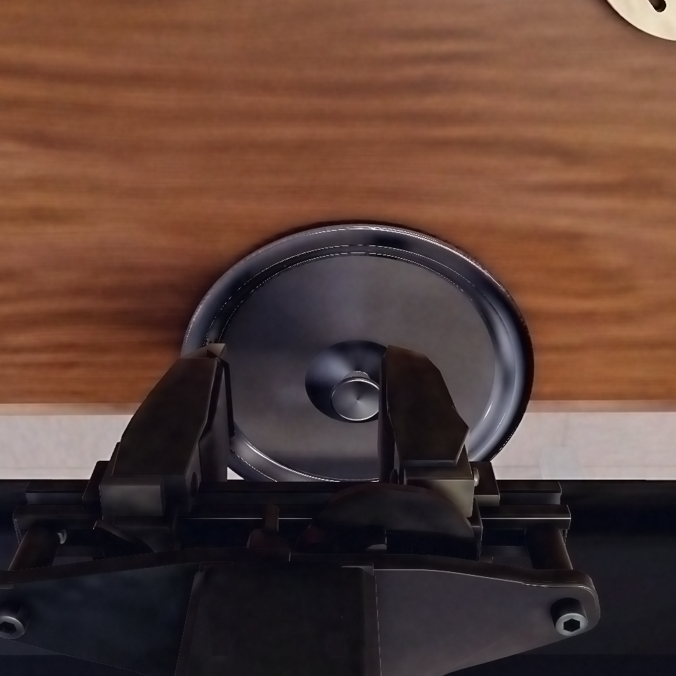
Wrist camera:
Would you say pixel (639, 348) is behind pixel (46, 576), depth-wise, from the camera's view?
[a] No
[b] Yes
Answer:
b
Checking: how far is pixel (258, 59) from my camera right now?
[a] 30.8 centimeters
[b] 19.1 centimeters
Answer:
b
depth from camera for pixel (360, 57)
[a] 12.2 centimeters
[b] 7.8 centimeters
[c] 29.8 centimeters
[d] 19.1 centimeters
Answer:
d
How far from the camera would you say pixel (526, 366) is?
[a] 7.1 centimeters
[b] 23.3 centimeters
[c] 12.9 centimeters
[d] 3.9 centimeters
Answer:
b
Estimate the true distance between pixel (639, 348) and pixel (131, 21).
[a] 15.6 centimeters
[b] 10.2 centimeters
Answer:
a
Which one is deeper in the image, pixel (263, 296) or pixel (131, 21)?
[a] pixel (263, 296)
[b] pixel (131, 21)
Answer:
a
